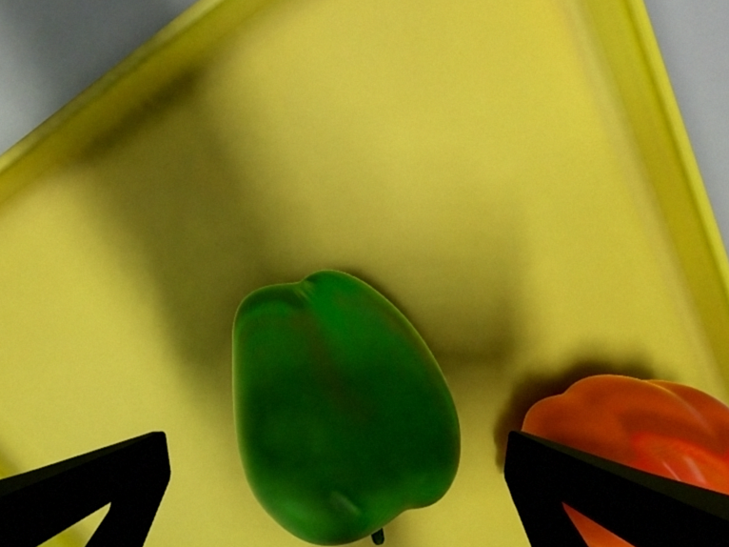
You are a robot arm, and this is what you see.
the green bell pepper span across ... 65 millimetres.
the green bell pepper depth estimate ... 98 millimetres.
